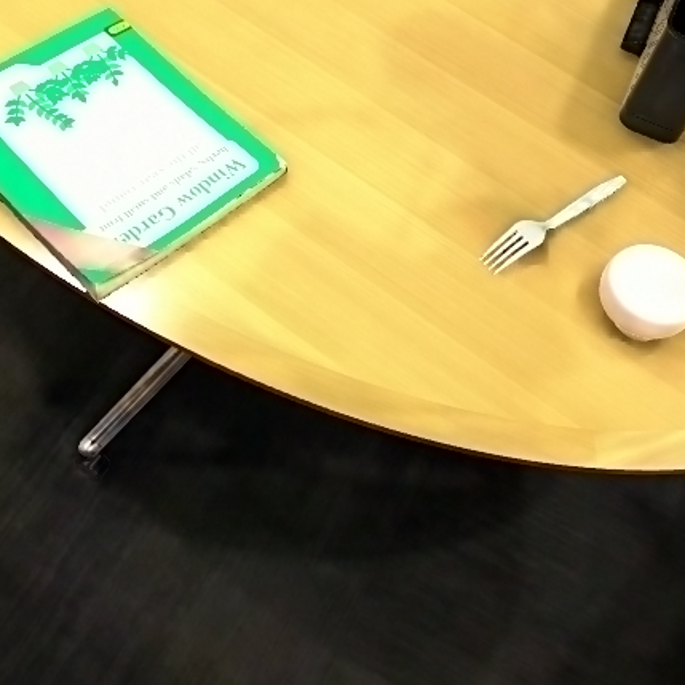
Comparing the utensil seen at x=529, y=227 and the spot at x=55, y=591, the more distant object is the spot at x=55, y=591.
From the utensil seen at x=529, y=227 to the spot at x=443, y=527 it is 566 mm.
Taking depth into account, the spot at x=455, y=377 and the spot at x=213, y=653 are 572 mm apart.
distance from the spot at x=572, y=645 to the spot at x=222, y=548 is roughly 427 mm
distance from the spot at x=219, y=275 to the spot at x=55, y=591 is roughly 574 mm
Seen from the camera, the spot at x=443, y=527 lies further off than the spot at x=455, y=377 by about 526 mm.
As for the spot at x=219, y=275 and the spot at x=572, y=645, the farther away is the spot at x=572, y=645.
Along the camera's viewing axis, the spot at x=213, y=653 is 1183 mm out.
